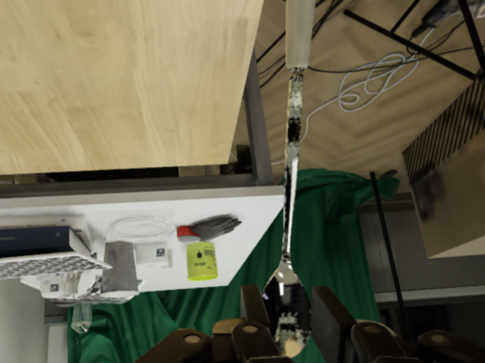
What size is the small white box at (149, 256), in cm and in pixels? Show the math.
Actual span ≈ 8.2 cm
Edges: (136, 257), (167, 255)
Span in the image = sqrt((167 - 136)^2 + (257 - 255)^2) = 31 px
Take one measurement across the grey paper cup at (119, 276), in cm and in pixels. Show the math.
Actual span ≈ 15.5 cm
Edges: (119, 240), (119, 297)
Span in the image = 297 - 240 = 57 px
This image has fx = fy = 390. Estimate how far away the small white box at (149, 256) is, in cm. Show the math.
Distance from the camera = focal length * actual span / span in the image = 390 * 8.2 / 31 = 103.2 cm
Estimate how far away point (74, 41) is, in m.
0.412
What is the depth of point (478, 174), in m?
1.711
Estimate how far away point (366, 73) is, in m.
1.591
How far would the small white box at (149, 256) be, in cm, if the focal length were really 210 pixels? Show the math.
Distance from the camera = focal length * actual span / span in the image = 210 * 8.2 / 31 = 55.5 cm
